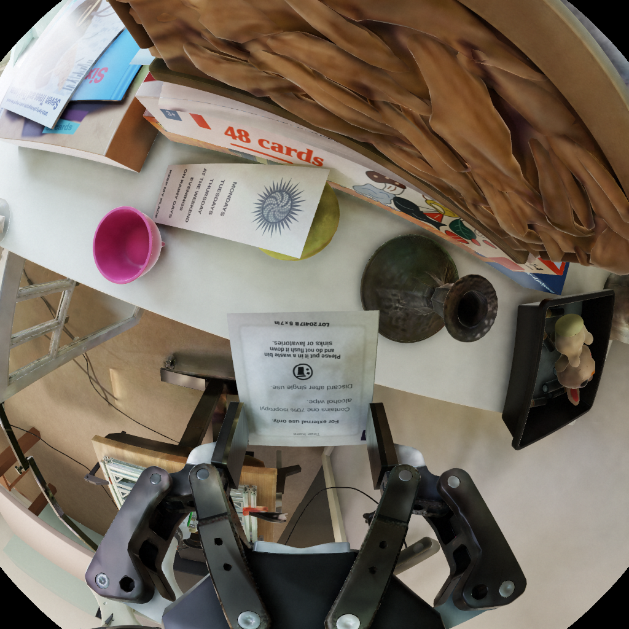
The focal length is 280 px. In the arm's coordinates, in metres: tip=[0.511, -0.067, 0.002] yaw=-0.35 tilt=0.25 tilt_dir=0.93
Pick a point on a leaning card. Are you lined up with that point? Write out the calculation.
Leaning card: pixel (254, 199)
Where the gripper would land: (300, 346)
Error right in the picture: about -0.028 m
Error up in the picture: about 0.110 m
Picture right, in the arm's axes = (cos(yaw), sin(yaw)) = (cos(-0.35), sin(-0.35)) = (0.939, -0.343)
Picture up, in the arm's axes = (-sin(yaw), cos(yaw)) = (0.343, 0.939)
Move = error right * picture right + error up * picture up = -0.028 * (0.939, -0.343) + 0.110 * (0.343, 0.939) = (0.011, 0.113) m
Target = tip + move = (0.511, -0.067) + (0.011, 0.113) = (0.522, 0.046) m
Distance to move = sqrt(0.011^2 + 0.113^2) = 0.114 m
Lined up (within 0.02 m)? 0.114 >= 0.02, so no
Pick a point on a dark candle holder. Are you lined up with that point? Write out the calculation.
Dark candle holder: pixel (421, 302)
Where the gripper would land: (300, 346)
Error right in the picture: about 0.086 m
Error up in the picture: about 0.043 m
Picture right, in the arm's axes = (cos(yaw), sin(yaw)) = (cos(-0.35), sin(-0.35)) = (0.939, -0.343)
Picture up, in the arm's axes = (-sin(yaw), cos(yaw)) = (0.343, 0.939)
Move = error right * picture right + error up * picture up = 0.086 * (0.939, -0.343) + 0.043 * (0.343, 0.939) = (0.096, 0.011) m
Target = tip + move = (0.511, -0.067) + (0.096, 0.011) = (0.607, -0.056) m
Distance to move = sqrt(0.096^2 + 0.011^2) = 0.097 m
Lined up (within 0.02 m)? 0.097 >= 0.02, so no
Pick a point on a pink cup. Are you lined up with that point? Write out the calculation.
Pink cup: pixel (136, 241)
Where the gripper would land: (300, 346)
Error right in the picture: about -0.141 m
Error up in the picture: about 0.094 m
Picture right, in the arm's axes = (cos(yaw), sin(yaw)) = (cos(-0.35), sin(-0.35)) = (0.939, -0.343)
Picture up, in the arm's axes = (-sin(yaw), cos(yaw)) = (0.343, 0.939)
Move = error right * picture right + error up * picture up = -0.141 * (0.939, -0.343) + 0.094 * (0.343, 0.939) = (-0.100, 0.137) m
Target = tip + move = (0.511, -0.067) + (-0.100, 0.137) = (0.411, 0.070) m
Distance to move = sqrt((-0.100)^2 + 0.137^2) = 0.170 m
Lined up (within 0.02 m)? 0.170 >= 0.02, so no
